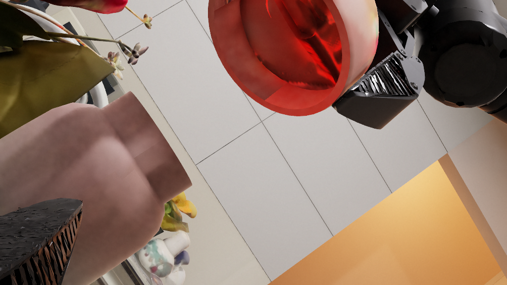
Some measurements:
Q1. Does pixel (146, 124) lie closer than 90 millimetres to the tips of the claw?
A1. No

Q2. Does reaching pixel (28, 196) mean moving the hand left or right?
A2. left

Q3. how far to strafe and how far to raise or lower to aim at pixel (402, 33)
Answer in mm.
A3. right 128, then up 22

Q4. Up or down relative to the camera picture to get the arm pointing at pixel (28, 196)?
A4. down

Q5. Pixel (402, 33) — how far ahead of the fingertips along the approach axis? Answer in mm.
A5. 191

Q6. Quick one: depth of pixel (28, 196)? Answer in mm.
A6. 287

